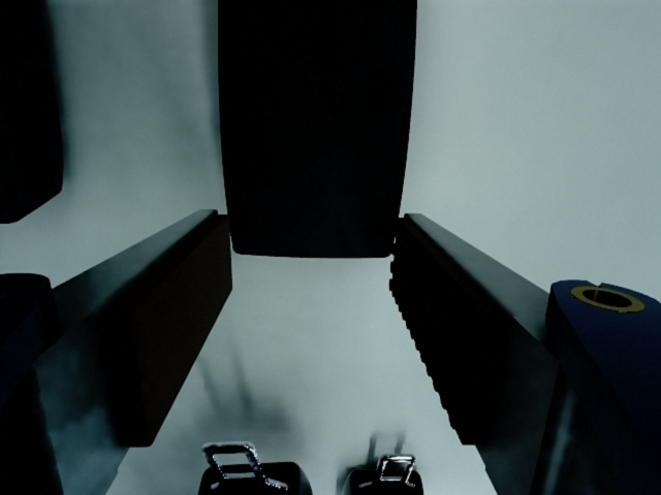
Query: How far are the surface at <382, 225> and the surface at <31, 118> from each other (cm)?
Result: Around 10.0 cm, point to point.
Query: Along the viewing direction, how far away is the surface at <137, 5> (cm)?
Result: I'd estimate 10.6 cm.
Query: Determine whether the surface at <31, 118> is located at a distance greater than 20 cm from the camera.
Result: no
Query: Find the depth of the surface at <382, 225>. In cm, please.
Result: I'd estimate 11.0 cm.
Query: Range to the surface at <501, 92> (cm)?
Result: Maybe 12.1 cm.
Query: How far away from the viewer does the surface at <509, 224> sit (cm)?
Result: That's 15.0 cm.
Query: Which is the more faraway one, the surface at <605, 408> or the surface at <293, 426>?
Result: I'd go with the surface at <293, 426>.
